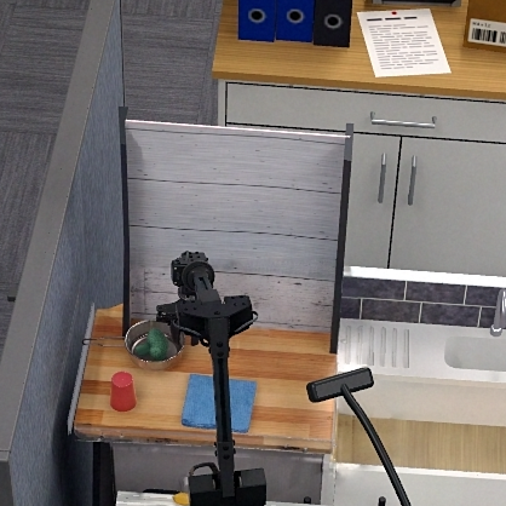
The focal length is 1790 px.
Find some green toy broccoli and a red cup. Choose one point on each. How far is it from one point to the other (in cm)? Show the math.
Green toy broccoli: at (159, 340), depth ≈ 283.4 cm
Red cup: at (119, 385), depth ≈ 274.8 cm
Offset across the image ≈ 8.3 cm
Depth offset = 283.4 - 274.8 = 8.6 cm
Distance = √(offset across the image² + depth offset²) = √(8.3² + 8.6²) = 12.0 cm
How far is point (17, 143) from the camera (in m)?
4.138
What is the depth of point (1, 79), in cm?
430.3
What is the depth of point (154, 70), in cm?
437.0
